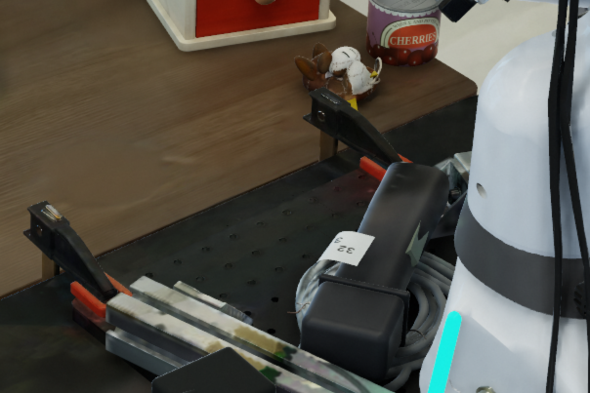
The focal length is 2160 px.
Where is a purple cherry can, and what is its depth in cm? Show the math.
Pixel: (384, 38)
Edge pixels: (366, 29), (438, 39)
Size in the image = sqrt((438 - 366)**2 + (39 - 29)**2) = 73 px
Actual size ~ 6.3 cm
Distance = focal length * actual size / size in the image = 2160 * 6.3 / 73 = 186.4 cm
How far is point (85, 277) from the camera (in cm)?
147.1
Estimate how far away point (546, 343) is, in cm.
124.4
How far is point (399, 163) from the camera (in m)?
1.54
